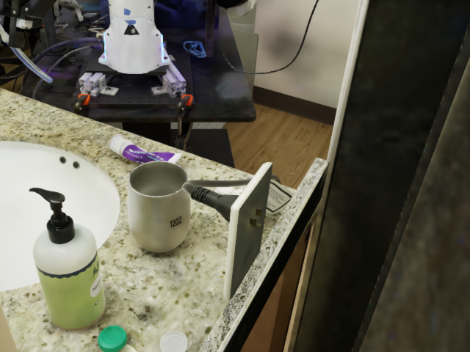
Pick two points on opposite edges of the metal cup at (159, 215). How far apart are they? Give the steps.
Physical span ≈ 12.6 cm
Edge pixels: (159, 160), (159, 252)
Apparent span = 252 − 160 = 92 px
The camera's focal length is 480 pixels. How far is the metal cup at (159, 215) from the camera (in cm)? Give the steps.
Depth = focal length × physical span ÷ apparent span = 480 × 12.6 ÷ 92 = 65.7 cm
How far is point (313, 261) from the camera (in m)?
0.905
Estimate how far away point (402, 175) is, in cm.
73.6
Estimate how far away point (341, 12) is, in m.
2.282
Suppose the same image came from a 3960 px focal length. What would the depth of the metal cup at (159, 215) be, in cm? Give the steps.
Depth = focal length × physical span ÷ apparent span = 3960 × 12.6 ÷ 92 = 542.3 cm
